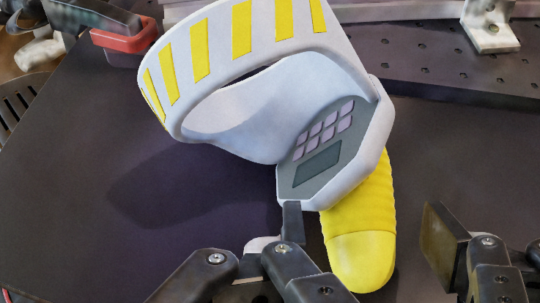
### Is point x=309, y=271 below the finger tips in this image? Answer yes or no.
Yes.

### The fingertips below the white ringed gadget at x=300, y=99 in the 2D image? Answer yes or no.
Yes.

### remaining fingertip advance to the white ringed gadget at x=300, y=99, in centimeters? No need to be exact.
The white ringed gadget at x=300, y=99: 5 cm.

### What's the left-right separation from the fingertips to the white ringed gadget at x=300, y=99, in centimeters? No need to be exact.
Best guess: 2 cm to the left.

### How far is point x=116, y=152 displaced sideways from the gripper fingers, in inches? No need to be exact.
From here, 5 in to the left.

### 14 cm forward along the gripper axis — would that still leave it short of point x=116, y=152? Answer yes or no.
no

